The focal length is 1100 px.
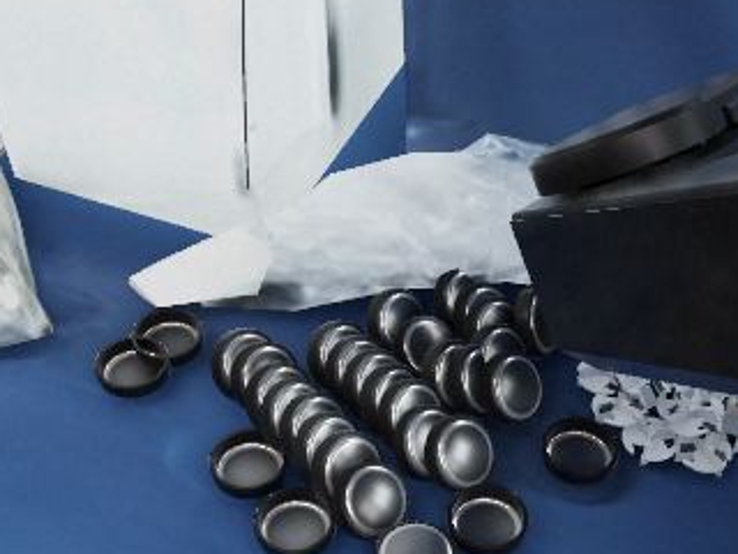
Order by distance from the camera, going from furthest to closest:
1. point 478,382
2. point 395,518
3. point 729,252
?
point 478,382 → point 395,518 → point 729,252

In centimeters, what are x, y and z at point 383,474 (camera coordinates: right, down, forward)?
(1.0, 13.8, 75.9)

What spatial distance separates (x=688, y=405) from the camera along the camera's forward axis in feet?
2.69

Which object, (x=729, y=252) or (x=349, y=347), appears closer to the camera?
(x=729, y=252)

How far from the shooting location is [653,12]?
33.89 inches

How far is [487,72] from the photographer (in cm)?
92.0

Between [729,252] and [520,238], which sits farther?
[520,238]

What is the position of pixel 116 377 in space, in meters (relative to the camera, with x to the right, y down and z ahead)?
(-0.198, 0.080, 0.875)

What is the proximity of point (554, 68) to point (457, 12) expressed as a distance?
92 mm

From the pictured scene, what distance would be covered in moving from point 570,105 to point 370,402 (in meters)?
0.32

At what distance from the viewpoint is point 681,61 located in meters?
0.89

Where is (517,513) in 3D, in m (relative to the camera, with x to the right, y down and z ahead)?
(0.106, 0.168, 0.765)

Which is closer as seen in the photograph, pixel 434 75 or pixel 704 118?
pixel 704 118

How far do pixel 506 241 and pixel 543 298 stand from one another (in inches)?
15.79

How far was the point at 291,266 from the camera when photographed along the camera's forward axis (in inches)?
36.24

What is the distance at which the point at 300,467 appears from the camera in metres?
0.77

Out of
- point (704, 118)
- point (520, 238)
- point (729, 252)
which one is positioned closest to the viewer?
point (729, 252)

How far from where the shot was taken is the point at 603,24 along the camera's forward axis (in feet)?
2.87

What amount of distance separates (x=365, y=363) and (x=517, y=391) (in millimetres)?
117

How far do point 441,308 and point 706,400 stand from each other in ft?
0.72

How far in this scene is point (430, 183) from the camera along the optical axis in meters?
0.89

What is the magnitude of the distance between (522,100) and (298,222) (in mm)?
215

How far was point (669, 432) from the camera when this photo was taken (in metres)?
0.81
